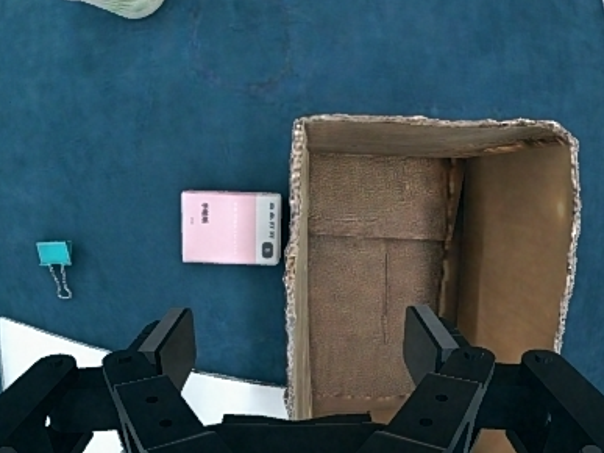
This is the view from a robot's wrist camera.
(1) What is the distance between the surface at (406, 380) and the surface at (255, 217), measured point to point (cm)?
Solution: 18.9
(2) The surface at (255, 217) — depth (cm)?
Solution: 31.5
(3) The teal binder clip at (52, 253) is how far from the camera (cm)?
Solution: 33.1
(4) When you look at this picture and think about how far things are from the camera, which would you say is nearer, the surface at (406, 380) or the surface at (518, 388)?
Solution: surface at (518, 388)
(5) Less than 57 centimetres from the camera: is that where the pink tissue pack at (247, 233) is?
Solution: yes
(6) Tell me which of the surface at (557, 285) and the surface at (44, 385) sits nearer to the lens.
Solution: surface at (44, 385)
(7) I'd like to know which is nearer the camera: the surface at (506, 303) or the surface at (565, 171).
Solution: surface at (565, 171)
